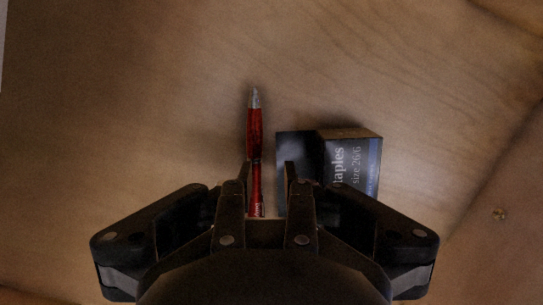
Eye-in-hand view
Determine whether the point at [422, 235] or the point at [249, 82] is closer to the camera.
The point at [422, 235].
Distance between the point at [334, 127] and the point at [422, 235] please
4.7 in.
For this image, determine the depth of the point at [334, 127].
8.1 in.
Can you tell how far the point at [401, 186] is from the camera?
8.7 in.
